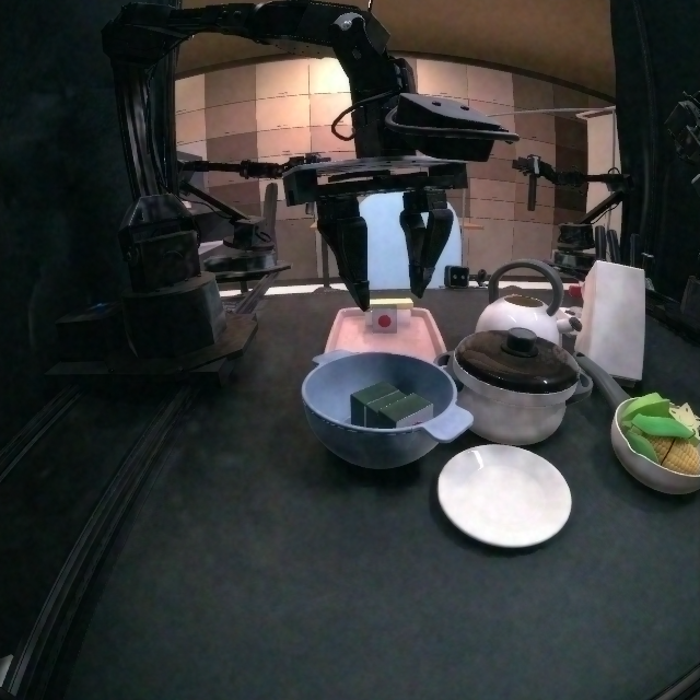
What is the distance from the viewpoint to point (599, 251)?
34.8 centimetres

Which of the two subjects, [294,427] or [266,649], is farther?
[294,427]

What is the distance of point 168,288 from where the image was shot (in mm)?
362

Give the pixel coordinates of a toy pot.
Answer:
(501, 419)

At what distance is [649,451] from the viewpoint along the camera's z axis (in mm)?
191

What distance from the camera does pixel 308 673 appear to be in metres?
0.118

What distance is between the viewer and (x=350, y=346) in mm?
460

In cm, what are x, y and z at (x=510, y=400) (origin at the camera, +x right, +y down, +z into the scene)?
(11.9, 3.8, 24.0)

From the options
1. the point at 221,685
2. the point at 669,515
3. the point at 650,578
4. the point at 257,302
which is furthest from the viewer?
the point at 257,302

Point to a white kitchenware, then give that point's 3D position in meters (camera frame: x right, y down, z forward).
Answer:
(514, 312), at (0.195, -0.045, 0.383)

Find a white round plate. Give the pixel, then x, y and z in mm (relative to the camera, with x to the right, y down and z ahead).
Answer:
[503,494], at (108, 102, 217)

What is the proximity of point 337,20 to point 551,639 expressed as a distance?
42.1cm

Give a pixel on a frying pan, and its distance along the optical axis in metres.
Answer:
(654, 475), 0.178 metres

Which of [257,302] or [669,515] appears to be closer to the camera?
[669,515]

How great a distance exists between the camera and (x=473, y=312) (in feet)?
1.909

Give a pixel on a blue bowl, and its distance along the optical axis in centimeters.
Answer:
(397, 370), 32.1 centimeters

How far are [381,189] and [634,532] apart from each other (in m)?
0.310

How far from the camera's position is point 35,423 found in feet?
0.865

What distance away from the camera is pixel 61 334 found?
367 millimetres

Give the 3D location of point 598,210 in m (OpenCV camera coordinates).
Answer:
(0.755, -0.423, 0.819)

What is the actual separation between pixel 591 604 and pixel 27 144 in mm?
777

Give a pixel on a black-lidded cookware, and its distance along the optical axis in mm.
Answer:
(546, 372), 239 mm

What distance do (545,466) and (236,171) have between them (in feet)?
2.902
